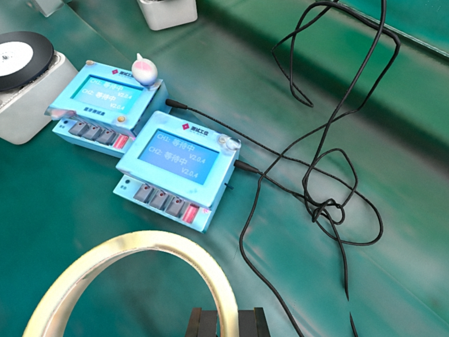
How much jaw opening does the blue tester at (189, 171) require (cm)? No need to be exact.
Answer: 10 centimeters
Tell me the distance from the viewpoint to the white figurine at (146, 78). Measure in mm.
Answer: 187 millimeters
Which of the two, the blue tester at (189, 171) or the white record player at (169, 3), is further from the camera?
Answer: the white record player
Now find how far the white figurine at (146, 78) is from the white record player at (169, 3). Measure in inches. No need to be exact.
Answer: 9 inches
